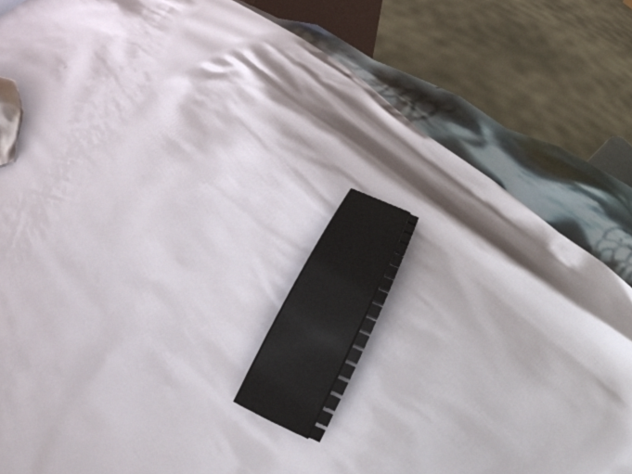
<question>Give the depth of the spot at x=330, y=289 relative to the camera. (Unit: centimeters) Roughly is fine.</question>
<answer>16</answer>
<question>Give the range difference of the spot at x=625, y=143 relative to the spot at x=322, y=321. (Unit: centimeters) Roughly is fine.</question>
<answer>81</answer>
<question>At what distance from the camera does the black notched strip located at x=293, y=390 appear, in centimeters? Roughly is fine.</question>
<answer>14</answer>
